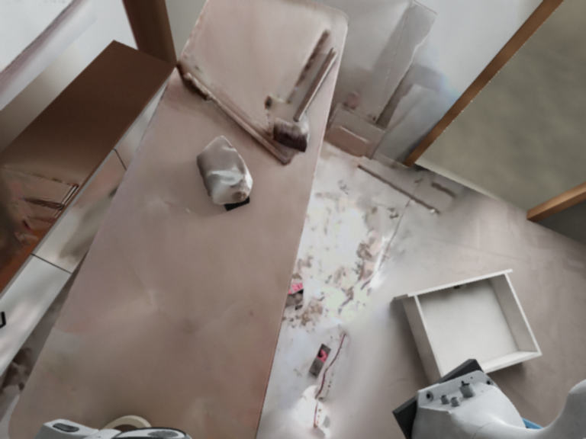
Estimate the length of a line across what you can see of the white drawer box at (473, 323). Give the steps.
True size: about 63.7 cm
Endpoints: (415, 343), (521, 308)
Apparent size = sqrt((521 - 415)^2 + (343 - 308)^2) = 112 px
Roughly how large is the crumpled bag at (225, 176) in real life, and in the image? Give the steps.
True size: about 14.2 cm
Endpoints: (210, 143), (237, 202)
Apparent size = sqrt((237 - 210)^2 + (202 - 143)^2) = 65 px
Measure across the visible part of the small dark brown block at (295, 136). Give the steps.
True size: about 8.9 cm
Endpoints: (273, 129), (308, 140)
Apparent size = sqrt((308 - 273)^2 + (140 - 129)^2) = 37 px
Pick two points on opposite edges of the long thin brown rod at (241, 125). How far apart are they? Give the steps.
True size: about 33.8 cm
Endpoints: (183, 75), (285, 163)
Apparent size = sqrt((285 - 183)^2 + (163 - 75)^2) = 135 px
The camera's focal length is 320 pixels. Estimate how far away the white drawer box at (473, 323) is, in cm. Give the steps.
Depth = focal length * true size / apparent size = 320 * 63.7 / 112 = 182.0 cm
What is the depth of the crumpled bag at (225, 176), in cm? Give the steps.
Depth = focal length * true size / apparent size = 320 * 14.2 / 65 = 69.9 cm
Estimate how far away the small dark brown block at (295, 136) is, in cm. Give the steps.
Depth = focal length * true size / apparent size = 320 * 8.9 / 37 = 77.0 cm
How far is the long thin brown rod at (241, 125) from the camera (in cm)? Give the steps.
Depth = focal length * true size / apparent size = 320 * 33.8 / 135 = 80.1 cm
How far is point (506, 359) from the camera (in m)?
1.73
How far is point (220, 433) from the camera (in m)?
0.55
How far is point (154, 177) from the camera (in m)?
0.71
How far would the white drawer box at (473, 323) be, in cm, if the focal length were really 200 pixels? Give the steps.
Depth = focal length * true size / apparent size = 200 * 63.7 / 112 = 113.8 cm
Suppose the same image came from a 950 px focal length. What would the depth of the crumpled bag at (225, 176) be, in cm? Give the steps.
Depth = focal length * true size / apparent size = 950 * 14.2 / 65 = 207.5 cm
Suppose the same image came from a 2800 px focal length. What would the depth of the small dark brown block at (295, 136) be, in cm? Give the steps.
Depth = focal length * true size / apparent size = 2800 * 8.9 / 37 = 673.5 cm
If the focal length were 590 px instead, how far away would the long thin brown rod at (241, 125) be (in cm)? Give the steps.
Depth = focal length * true size / apparent size = 590 * 33.8 / 135 = 147.7 cm
